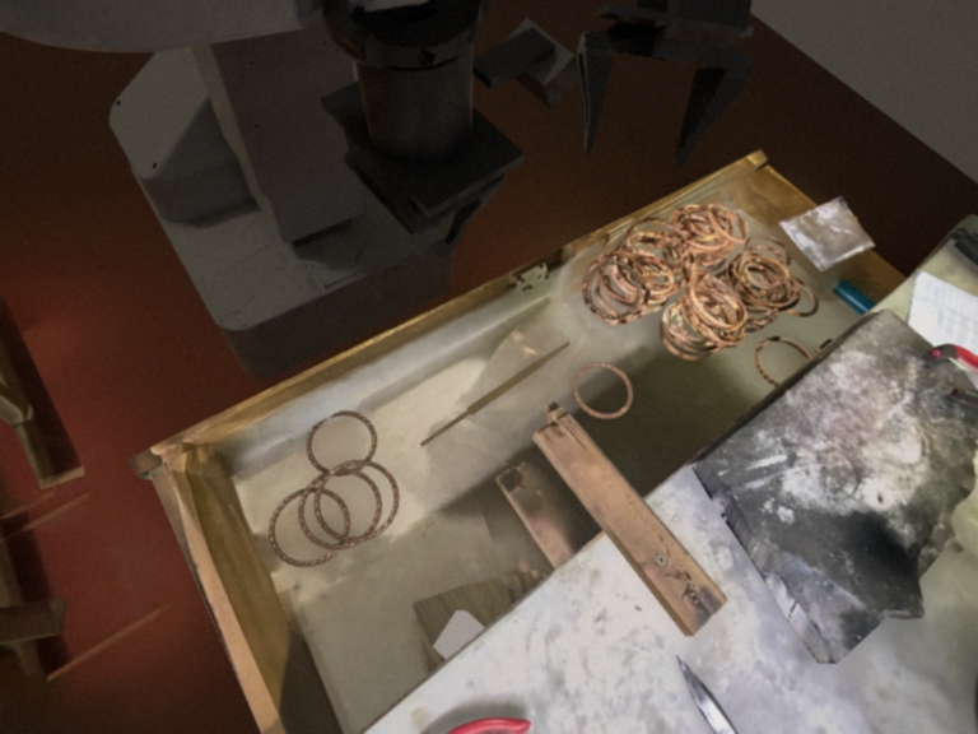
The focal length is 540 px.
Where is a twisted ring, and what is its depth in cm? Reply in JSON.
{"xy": [395, 487], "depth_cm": 41.7}
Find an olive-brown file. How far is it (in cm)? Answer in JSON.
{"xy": [540, 362], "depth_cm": 49.8}
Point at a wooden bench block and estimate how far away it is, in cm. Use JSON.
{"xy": [583, 473], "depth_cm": 34.6}
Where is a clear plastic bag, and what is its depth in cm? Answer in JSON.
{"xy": [828, 227], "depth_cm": 58.1}
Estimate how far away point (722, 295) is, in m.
0.519
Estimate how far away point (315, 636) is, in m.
0.377
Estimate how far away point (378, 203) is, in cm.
110.4
